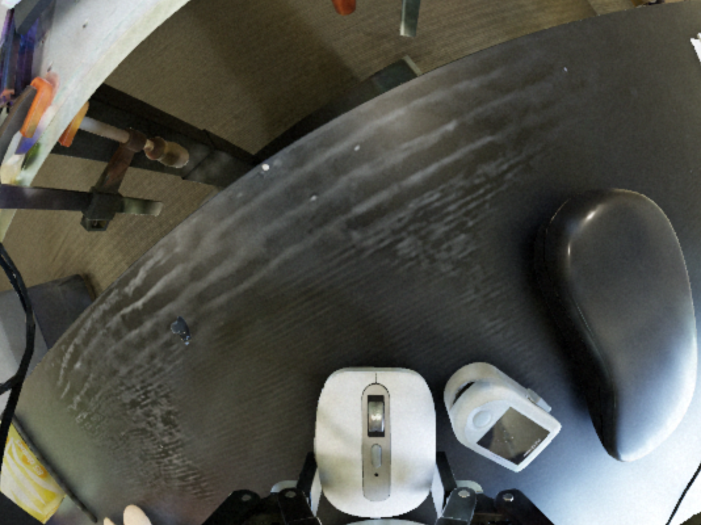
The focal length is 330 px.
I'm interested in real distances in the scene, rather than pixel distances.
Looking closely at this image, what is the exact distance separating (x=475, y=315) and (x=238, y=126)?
925mm

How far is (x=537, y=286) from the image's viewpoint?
0.502ft

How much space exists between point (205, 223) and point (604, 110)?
23.0 cm

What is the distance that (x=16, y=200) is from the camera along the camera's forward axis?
0.534ft

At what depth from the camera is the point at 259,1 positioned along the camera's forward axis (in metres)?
0.826

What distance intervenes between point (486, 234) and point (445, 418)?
0.102m

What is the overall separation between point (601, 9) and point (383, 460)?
1.504m

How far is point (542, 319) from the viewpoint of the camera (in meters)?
0.155

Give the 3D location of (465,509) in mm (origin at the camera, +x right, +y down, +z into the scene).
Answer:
(43, 96, 99)

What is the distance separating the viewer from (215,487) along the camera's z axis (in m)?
0.184

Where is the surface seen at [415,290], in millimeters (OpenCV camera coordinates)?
(31, 14, 158)

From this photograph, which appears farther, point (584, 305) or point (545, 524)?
point (584, 305)

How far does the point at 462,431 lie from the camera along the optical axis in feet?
0.422

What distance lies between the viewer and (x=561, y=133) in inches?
5.60

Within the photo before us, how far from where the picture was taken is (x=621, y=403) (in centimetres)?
11.5

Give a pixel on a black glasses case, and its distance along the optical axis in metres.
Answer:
(615, 263), 0.107 metres

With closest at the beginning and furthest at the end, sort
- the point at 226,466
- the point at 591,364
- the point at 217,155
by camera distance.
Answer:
1. the point at 591,364
2. the point at 226,466
3. the point at 217,155

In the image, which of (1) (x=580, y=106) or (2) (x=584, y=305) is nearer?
(2) (x=584, y=305)

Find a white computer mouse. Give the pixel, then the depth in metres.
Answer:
(377, 453), 0.131 metres
